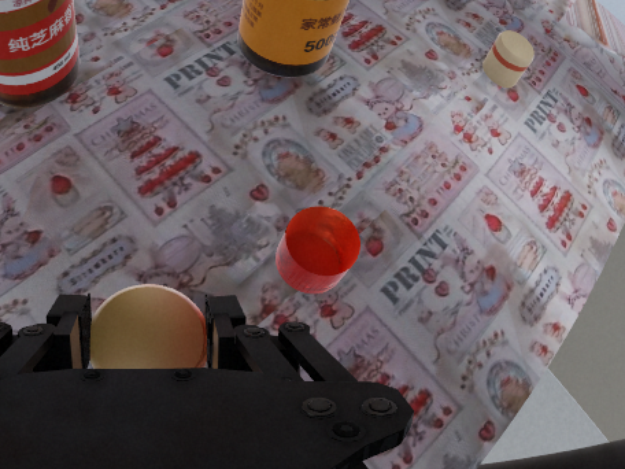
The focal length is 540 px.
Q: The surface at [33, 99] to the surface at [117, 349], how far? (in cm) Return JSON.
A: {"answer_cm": 20.1}
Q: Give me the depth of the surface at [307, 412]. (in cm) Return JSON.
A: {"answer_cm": 8.4}
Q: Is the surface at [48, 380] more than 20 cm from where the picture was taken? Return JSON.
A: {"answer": false}
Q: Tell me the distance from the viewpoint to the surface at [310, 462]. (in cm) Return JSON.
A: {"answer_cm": 7.1}
